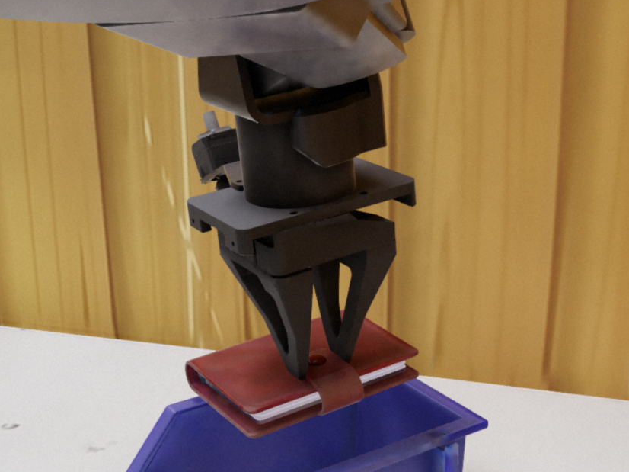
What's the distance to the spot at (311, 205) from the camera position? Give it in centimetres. about 55.6cm
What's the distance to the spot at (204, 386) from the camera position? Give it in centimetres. about 64.3cm
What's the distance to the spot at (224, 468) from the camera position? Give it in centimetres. about 68.3cm
